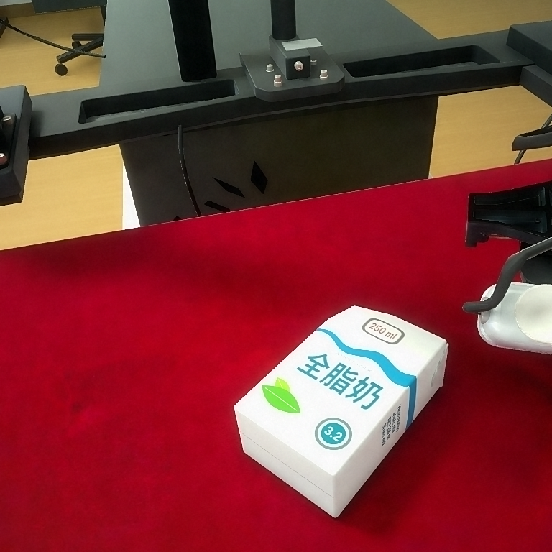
For point 203,237 versus point 155,374, closer to the camera is point 155,374.
Point 216,168 is farther from the camera than point 306,313 by 13.0 in.
Between point 54,6 and point 216,168, the distance is 25.7 in.
